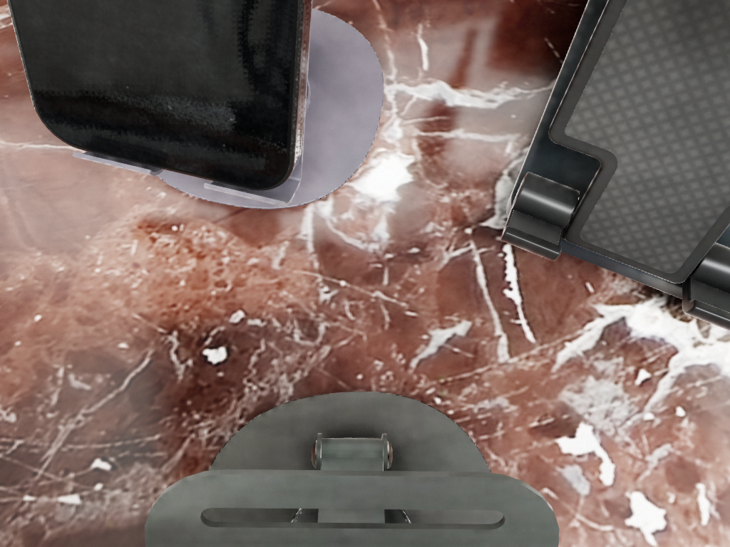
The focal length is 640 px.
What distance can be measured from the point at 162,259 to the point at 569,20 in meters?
0.168

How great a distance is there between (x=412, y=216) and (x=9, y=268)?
0.410 ft

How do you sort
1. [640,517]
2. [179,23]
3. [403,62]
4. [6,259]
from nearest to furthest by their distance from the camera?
1. [179,23]
2. [640,517]
3. [6,259]
4. [403,62]

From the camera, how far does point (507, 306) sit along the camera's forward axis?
0.634 ft

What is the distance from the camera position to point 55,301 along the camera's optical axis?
19.1cm

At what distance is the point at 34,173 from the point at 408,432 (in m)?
0.145

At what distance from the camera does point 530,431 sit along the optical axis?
18.0 centimetres

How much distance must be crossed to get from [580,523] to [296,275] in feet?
0.349

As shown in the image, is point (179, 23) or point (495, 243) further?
point (495, 243)

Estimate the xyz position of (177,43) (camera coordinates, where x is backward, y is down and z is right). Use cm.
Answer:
(-14.6, -5.3, -4.3)

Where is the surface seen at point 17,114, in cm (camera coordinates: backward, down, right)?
(-21.4, -5.4, -11.7)

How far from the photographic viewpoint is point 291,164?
0.527 ft

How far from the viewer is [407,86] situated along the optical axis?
222 mm

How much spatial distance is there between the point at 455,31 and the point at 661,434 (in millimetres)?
151

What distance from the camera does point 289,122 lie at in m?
0.153

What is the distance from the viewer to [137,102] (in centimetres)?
15.8

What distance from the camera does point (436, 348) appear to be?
18.8cm

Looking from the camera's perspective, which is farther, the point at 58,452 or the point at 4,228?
the point at 4,228

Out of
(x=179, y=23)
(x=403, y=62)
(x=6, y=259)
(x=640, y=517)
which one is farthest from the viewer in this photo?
(x=403, y=62)

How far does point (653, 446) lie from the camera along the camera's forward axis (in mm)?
179

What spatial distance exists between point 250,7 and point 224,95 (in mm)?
23

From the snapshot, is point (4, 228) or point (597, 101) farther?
point (4, 228)

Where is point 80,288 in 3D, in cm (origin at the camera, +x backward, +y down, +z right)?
(-19.2, 0.5, -8.6)
